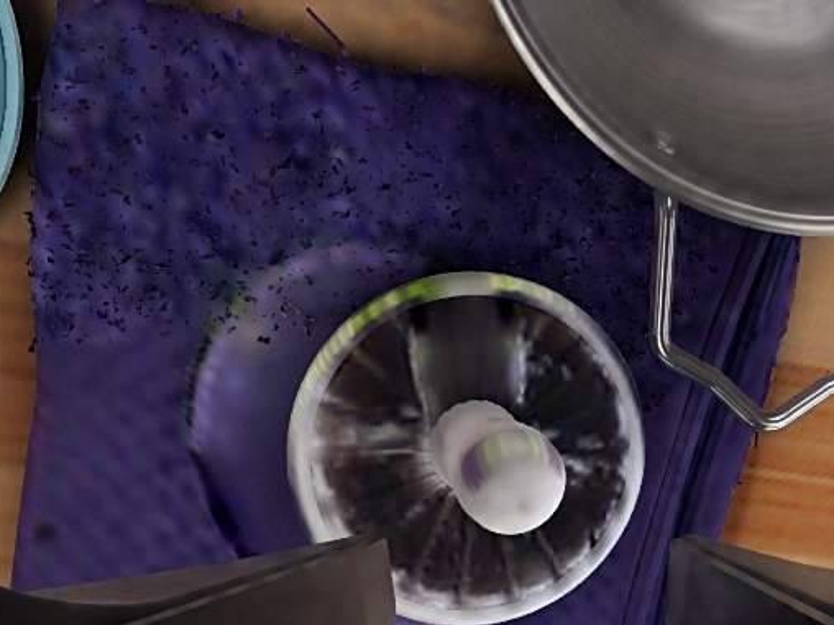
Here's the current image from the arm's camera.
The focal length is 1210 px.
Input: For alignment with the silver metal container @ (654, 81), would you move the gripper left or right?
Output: right
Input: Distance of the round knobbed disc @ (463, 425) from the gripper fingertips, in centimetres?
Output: 3 cm
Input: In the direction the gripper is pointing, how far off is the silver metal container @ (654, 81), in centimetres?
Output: 7 cm
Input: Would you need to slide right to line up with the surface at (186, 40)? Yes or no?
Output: no
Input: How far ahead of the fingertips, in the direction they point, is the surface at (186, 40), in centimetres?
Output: 6 cm
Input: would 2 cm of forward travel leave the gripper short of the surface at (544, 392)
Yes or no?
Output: yes
